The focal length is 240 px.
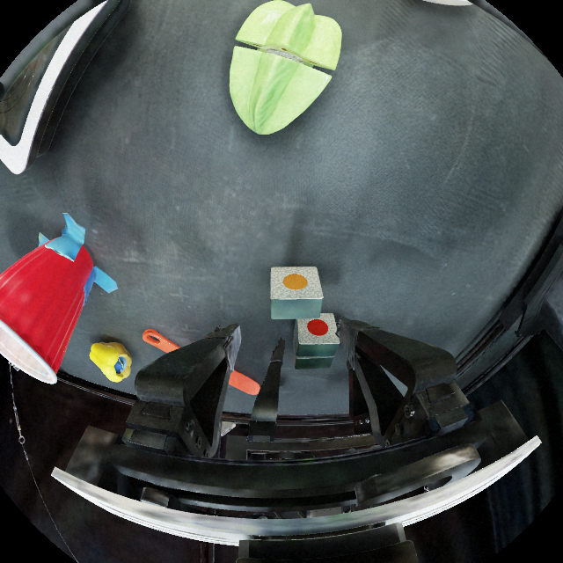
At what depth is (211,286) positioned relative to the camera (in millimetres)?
204

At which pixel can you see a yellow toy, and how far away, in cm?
(109,359), 23.2 cm

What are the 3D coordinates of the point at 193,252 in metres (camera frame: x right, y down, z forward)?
(-0.069, -0.023, 0.180)

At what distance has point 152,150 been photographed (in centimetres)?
12.6

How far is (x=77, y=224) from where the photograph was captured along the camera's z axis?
154 mm

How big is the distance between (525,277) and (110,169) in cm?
47.5

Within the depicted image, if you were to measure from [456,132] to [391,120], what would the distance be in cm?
5.5

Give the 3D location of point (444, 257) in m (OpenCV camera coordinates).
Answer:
(0.152, -0.023, 0.187)

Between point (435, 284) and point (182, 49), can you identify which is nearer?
point (182, 49)

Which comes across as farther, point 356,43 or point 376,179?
point 376,179

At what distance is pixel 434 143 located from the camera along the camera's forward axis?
4.87 inches

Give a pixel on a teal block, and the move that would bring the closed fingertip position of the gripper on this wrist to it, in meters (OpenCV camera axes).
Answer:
(295, 285), offset (0.006, -0.024, 0.028)

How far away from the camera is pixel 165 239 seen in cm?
17.2

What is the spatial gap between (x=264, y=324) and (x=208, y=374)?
0.148 meters

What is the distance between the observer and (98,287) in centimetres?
20.2

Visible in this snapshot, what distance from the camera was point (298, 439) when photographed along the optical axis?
6.09 inches

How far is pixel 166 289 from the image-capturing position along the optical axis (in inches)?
8.09

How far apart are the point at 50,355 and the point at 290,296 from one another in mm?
188

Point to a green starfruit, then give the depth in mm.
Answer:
(298,37), 62 mm
